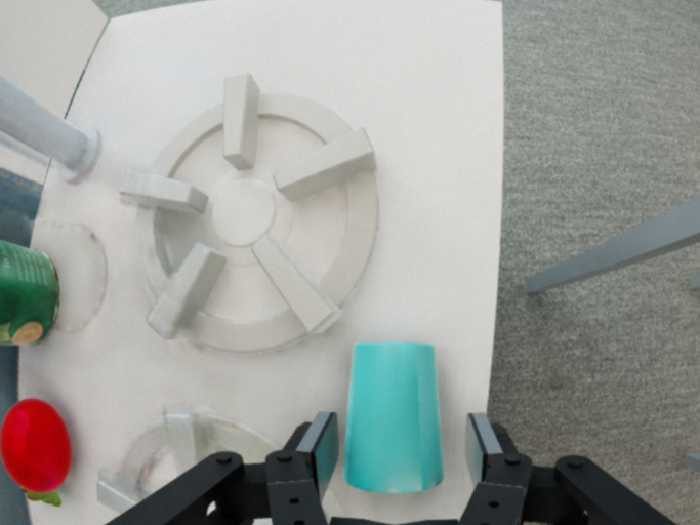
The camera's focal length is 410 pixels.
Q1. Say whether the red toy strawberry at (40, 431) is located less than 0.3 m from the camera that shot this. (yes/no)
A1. yes

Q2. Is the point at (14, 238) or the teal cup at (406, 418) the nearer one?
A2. teal cup at (406, 418)

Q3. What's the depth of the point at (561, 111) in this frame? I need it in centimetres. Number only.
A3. 67.7

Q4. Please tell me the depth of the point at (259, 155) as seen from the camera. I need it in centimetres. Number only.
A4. 20.0

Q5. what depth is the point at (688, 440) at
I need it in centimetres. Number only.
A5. 54.2

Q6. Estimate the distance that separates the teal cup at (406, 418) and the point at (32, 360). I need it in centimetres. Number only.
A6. 24.2

